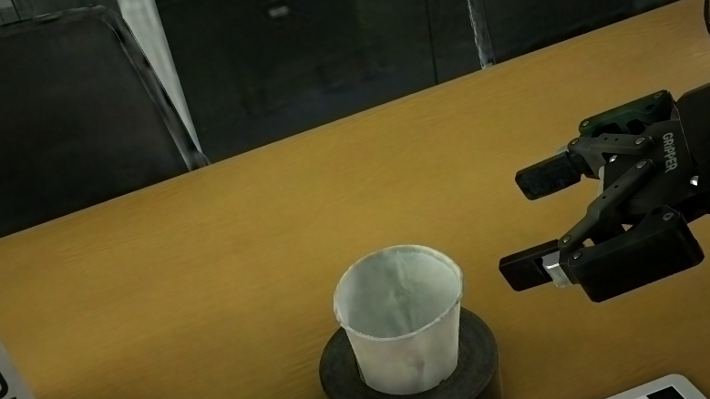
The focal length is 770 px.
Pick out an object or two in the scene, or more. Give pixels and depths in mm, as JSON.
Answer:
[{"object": "white cup", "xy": [389, 309], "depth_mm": 567}]

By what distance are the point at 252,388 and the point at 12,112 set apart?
0.559m

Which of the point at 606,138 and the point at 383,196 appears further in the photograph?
the point at 383,196

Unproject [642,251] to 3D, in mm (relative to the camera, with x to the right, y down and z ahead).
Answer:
(139, 26, 377)

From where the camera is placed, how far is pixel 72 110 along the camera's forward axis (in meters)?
0.971

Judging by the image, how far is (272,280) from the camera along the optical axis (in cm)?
72.6

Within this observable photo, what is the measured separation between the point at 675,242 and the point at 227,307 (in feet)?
1.428

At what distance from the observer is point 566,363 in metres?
0.573

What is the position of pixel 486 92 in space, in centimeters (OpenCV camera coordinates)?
(16.7, -13.6, 98.6)

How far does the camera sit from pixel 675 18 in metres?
1.072

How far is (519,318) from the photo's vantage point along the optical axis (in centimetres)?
62.2

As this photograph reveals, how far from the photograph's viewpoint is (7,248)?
0.871 metres

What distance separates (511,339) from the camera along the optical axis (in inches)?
23.76

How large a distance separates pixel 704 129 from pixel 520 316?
27.3 cm

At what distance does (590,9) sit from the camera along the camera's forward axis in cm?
119.5

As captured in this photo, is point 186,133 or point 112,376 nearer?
point 112,376

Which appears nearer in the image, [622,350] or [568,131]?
[622,350]

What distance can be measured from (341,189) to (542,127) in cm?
24.2
